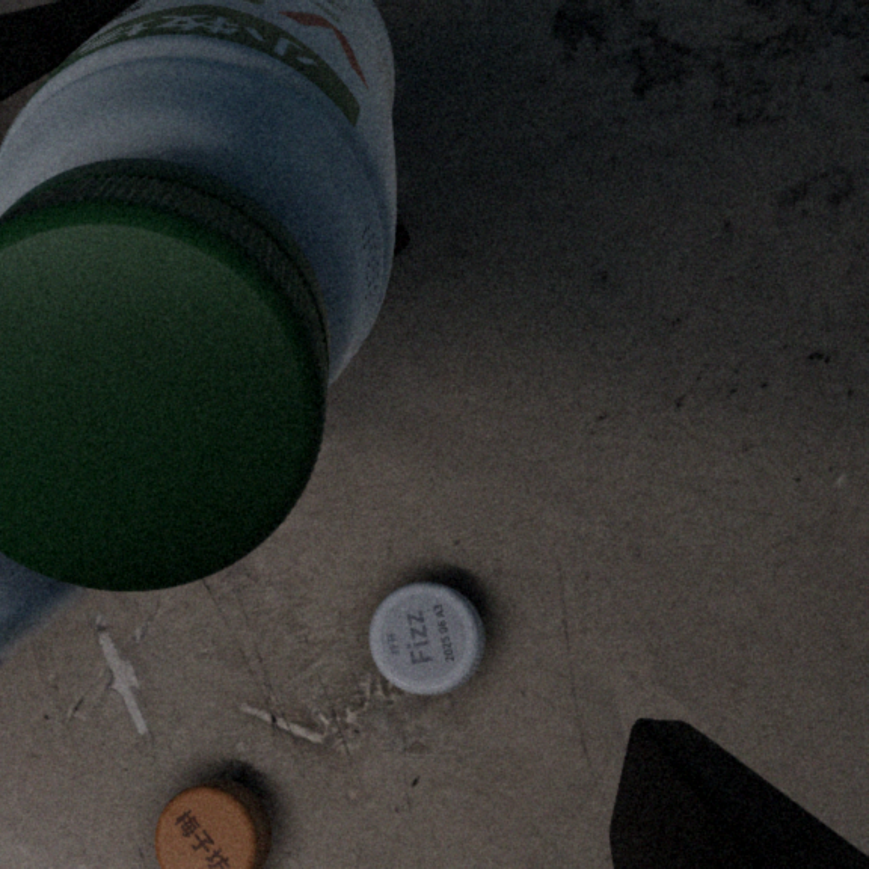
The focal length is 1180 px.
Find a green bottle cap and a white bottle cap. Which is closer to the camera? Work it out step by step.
Green bottle cap: at (85, 451), depth ≈ 11.1 cm
White bottle cap: at (415, 644), depth ≈ 31.6 cm
Compare the depths: 11.1 < 31.6
Closer: green bottle cap
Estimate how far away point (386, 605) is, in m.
0.320
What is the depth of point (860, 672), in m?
0.301
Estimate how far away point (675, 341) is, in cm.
32.9
